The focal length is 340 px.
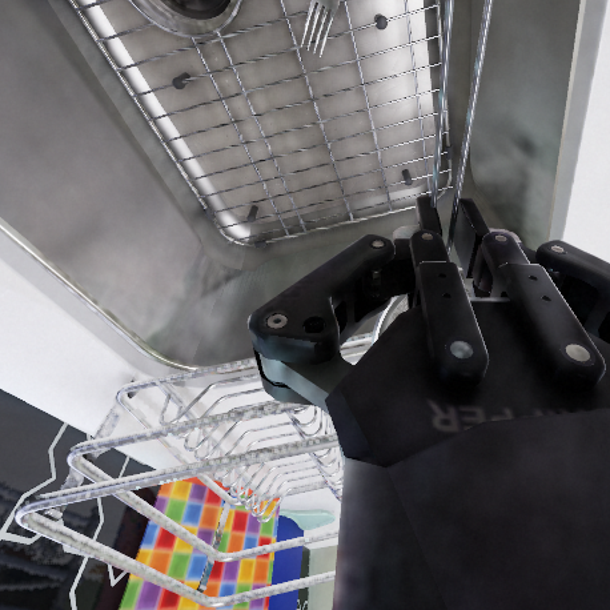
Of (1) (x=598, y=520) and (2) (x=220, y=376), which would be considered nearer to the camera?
(1) (x=598, y=520)

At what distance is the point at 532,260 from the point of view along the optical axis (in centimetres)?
10.8

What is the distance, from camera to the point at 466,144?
0.123 meters

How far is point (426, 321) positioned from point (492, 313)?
0.023 m

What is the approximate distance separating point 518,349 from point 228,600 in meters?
0.574

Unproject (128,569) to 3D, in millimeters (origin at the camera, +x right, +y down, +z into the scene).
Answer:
(-152, 240, 396)

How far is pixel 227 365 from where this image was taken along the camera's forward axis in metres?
0.355

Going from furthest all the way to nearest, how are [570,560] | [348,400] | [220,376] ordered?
[220,376] → [348,400] → [570,560]

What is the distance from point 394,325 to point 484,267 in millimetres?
53

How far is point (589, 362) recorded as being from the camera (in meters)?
0.065

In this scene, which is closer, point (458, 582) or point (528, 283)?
point (458, 582)

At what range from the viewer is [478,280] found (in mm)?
122

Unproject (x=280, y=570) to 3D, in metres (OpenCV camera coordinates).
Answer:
(-0.025, 0.498, 0.754)

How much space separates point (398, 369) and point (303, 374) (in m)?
0.024

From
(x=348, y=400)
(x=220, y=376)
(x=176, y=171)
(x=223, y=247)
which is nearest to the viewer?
(x=348, y=400)

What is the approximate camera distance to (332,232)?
52.1 cm

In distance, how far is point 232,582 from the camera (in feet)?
1.939

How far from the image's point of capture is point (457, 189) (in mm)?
136

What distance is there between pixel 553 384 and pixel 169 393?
0.365m

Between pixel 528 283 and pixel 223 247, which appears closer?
pixel 528 283

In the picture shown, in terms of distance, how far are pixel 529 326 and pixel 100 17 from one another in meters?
0.492

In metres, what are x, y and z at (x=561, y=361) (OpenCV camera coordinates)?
(0.056, 0.012, 0.066)

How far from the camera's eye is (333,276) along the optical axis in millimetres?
103
